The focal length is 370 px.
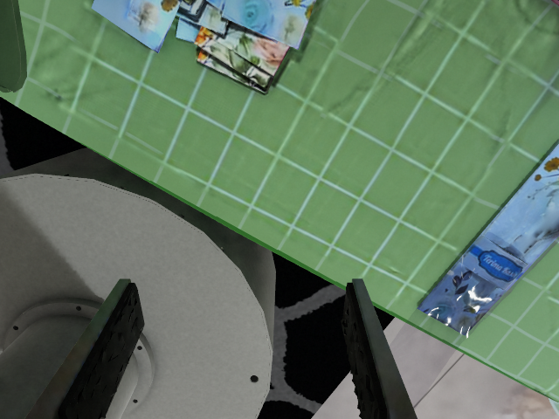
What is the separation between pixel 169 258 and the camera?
0.44 meters

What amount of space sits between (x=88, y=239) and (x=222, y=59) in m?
0.28

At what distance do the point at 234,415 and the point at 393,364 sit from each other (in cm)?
49.5

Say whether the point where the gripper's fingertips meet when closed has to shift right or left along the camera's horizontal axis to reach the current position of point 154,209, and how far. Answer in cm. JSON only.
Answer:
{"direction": "left", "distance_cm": 12.9}

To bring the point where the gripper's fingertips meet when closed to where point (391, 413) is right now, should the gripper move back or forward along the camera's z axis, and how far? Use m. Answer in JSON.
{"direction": "back", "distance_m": 0.052}

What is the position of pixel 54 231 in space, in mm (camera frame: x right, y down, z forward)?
(-264, 26, 432)

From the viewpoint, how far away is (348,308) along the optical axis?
134 mm

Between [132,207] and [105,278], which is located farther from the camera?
[105,278]

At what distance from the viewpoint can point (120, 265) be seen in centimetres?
44.6

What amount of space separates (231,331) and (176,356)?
0.280 ft

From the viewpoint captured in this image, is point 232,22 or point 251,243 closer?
point 232,22

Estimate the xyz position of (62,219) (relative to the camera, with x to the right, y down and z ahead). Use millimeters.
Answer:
(-252, 12, 427)

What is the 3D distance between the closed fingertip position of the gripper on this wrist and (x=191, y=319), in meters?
0.36

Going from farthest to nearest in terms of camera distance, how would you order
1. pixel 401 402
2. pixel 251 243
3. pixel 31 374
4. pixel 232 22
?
pixel 251 243
pixel 31 374
pixel 232 22
pixel 401 402

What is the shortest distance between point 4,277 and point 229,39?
0.41m

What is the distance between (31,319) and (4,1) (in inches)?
17.65

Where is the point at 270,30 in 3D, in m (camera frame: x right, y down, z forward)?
(-0.007, -0.129, 0.266)

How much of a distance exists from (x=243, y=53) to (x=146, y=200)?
21.7 cm

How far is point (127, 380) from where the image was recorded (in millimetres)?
447

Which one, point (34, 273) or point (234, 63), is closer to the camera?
point (234, 63)

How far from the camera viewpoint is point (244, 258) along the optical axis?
47.9cm

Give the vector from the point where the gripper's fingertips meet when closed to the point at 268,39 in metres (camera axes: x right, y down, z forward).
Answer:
(0.006, -0.163, 0.129)

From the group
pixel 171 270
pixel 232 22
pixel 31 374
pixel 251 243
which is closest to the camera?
pixel 232 22

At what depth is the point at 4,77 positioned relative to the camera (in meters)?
0.13

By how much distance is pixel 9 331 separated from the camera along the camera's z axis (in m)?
0.47

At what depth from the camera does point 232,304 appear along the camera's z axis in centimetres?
46.2

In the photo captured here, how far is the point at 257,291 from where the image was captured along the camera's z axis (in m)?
0.47
